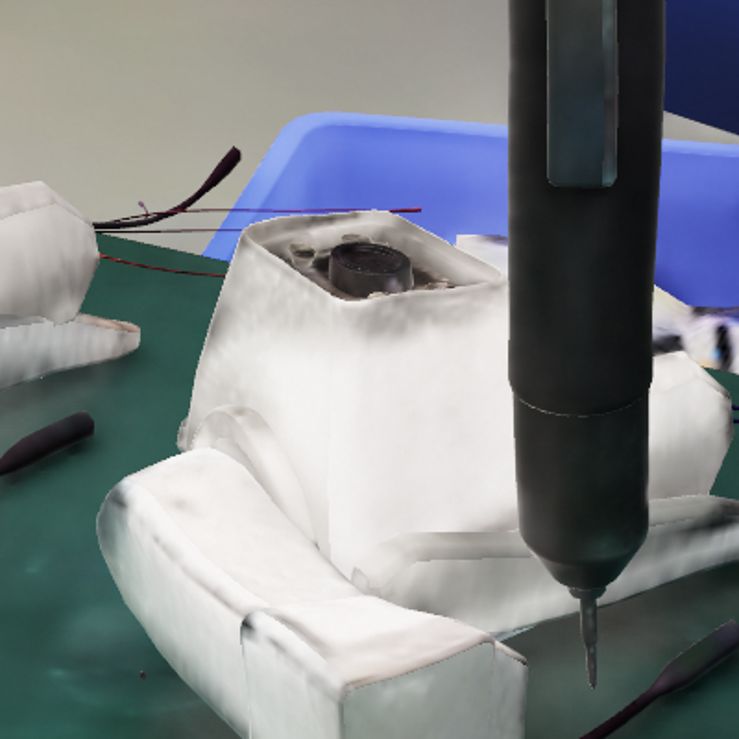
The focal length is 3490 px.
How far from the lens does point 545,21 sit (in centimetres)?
80.2

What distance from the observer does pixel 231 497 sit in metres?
0.919

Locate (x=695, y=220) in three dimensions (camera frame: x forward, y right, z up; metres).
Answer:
(2.348, 0.219, 0.100)

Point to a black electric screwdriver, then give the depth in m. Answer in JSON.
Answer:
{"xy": [581, 23], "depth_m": 0.795}

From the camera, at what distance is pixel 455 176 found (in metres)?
2.382

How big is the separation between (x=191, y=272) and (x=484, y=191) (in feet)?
4.131

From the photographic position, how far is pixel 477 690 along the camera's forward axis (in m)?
0.863

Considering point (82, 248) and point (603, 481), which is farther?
point (82, 248)

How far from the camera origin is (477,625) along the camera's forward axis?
931mm

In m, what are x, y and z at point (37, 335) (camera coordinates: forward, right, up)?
(1.087, -0.103, 0.011)

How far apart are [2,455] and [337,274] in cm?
17.3

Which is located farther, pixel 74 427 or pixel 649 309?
pixel 74 427

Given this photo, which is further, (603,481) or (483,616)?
(483,616)

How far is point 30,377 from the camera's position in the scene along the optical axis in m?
1.089

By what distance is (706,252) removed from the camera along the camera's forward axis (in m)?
2.357

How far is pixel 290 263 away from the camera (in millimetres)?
942

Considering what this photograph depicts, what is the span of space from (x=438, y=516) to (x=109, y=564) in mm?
91

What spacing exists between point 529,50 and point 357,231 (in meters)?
0.159
